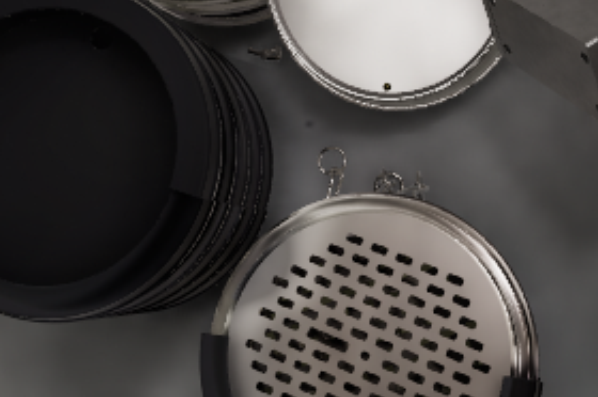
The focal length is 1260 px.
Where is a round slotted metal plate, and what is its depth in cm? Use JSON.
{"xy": [368, 214], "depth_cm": 57.7}
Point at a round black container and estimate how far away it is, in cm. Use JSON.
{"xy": [33, 299], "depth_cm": 55.5}
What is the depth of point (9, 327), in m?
0.706
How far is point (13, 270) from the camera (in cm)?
58.1
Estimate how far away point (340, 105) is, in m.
0.691
